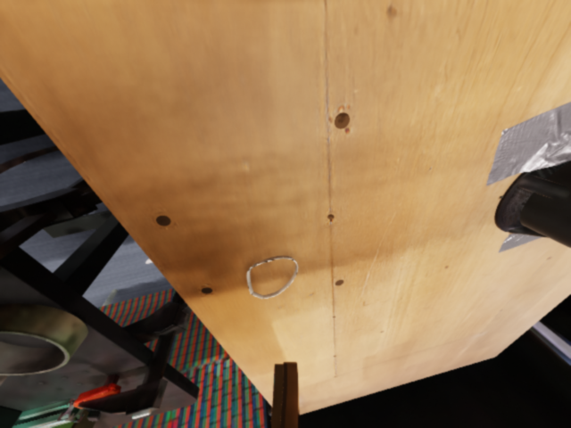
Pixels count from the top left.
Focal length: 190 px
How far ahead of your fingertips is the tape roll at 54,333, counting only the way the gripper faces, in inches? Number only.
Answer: 2.6
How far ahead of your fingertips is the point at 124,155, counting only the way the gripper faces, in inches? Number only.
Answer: 1.1
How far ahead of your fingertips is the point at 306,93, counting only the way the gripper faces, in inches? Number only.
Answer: 1.3
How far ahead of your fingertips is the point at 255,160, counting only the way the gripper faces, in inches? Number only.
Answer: 1.7
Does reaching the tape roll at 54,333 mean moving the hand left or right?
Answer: left
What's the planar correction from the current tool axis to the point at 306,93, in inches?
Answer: 0.4 right; 5.7 up
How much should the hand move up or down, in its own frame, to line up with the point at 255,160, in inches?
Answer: 4.4 up
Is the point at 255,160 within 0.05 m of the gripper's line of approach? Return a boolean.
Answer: false
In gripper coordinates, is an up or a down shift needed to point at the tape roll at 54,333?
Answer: down
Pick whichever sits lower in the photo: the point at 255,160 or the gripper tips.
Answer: the gripper tips
